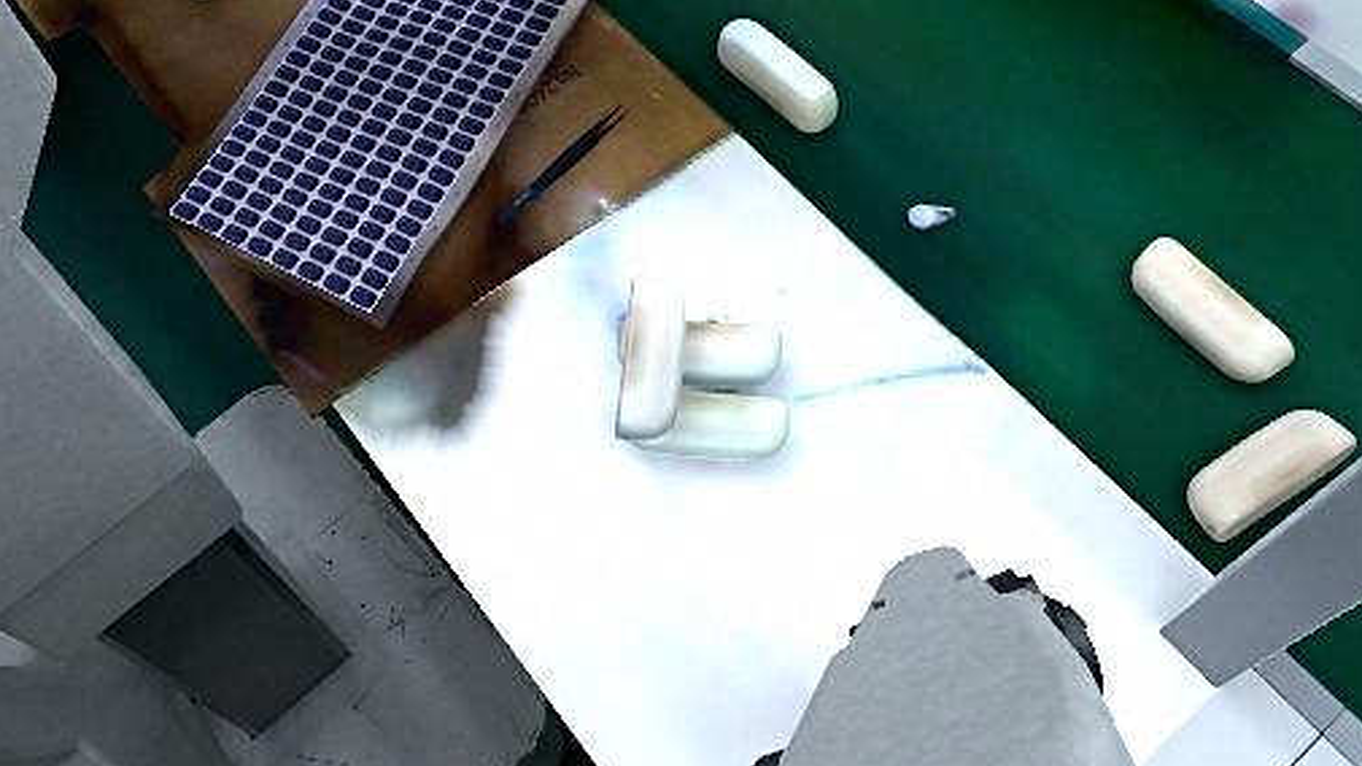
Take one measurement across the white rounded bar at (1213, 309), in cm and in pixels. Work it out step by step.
Physical size ≈ 4.4 cm
Edges: (1186, 341), (1232, 289)
Apparent size = √((1232 - 1186)² + (341 - 289)²) = 69 px
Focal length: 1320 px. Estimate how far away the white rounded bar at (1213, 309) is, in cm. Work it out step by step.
Depth = focal length · physical size / apparent size = 1320 · 4.4 / 69 = 84.2 cm
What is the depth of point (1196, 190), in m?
0.93
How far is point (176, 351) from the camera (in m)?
1.80
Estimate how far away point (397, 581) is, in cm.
136.2
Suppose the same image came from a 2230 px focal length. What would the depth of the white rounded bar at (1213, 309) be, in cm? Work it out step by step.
Depth = focal length · physical size / apparent size = 2230 · 4.4 / 69 = 142.2 cm
